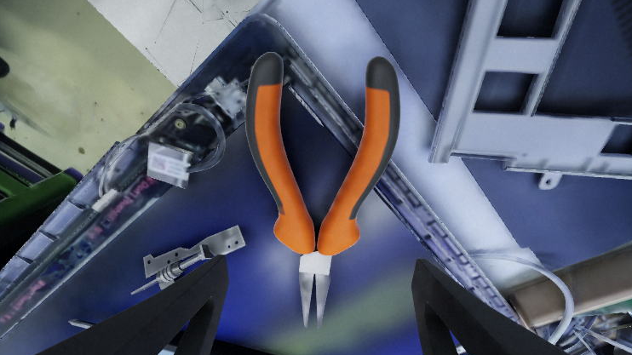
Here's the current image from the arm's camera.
How far does the camera sit from the silver metal hinge bracket @ (215,245)?
=> 7.0 in.
Which sits in front relative to the camera, the point at (254,31) or the point at (407,204)?
=> The point at (254,31).
Estimate the real-world distance between the grey drive bracket @ (511,135) and the silver metal hinge bracket @ (215,245).
=> 6.6 in.
Need depth of the grey drive bracket @ (511,135) from the camera.
=> 5.8 in.
Order the orange needle nose pliers @ (270,144) and the point at (613,339) by distance to the camera: which is closest?
=> The orange needle nose pliers @ (270,144).
Estimate the distance from the camera to the point at (458,88).
=> 5.4 in.
